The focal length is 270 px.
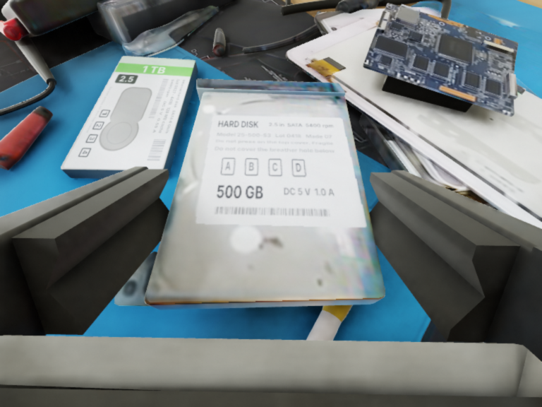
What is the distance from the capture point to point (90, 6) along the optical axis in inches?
8.00

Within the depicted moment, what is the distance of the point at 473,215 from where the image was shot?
0.057 m

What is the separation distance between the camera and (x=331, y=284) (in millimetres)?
84

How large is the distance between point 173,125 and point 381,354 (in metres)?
0.172

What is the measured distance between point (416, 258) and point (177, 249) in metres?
0.072

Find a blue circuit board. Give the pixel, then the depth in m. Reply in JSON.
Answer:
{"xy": [431, 63], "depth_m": 0.156}

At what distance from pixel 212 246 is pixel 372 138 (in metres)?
0.130

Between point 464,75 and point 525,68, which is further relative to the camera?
point 525,68

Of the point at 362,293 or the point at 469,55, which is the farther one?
the point at 469,55

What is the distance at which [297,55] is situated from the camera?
0.634 feet

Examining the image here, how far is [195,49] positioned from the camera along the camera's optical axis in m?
0.231

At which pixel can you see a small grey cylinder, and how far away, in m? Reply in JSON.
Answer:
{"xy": [219, 45], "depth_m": 0.216}

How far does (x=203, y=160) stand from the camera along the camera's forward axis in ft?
0.356

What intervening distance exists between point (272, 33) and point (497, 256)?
25.9 centimetres

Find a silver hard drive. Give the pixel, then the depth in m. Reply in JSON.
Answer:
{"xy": [284, 150], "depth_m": 0.112}

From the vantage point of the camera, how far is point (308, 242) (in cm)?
9.1

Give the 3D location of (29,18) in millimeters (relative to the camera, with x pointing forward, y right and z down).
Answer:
(184, -165, -127)

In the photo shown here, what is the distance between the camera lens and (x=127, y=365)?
0.92 inches

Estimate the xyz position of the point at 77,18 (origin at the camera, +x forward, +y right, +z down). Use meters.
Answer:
(0.201, -0.144, -0.139)

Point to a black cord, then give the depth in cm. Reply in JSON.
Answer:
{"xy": [32, 100], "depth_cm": 18.4}

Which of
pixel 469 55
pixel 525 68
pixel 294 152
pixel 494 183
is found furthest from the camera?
pixel 525 68
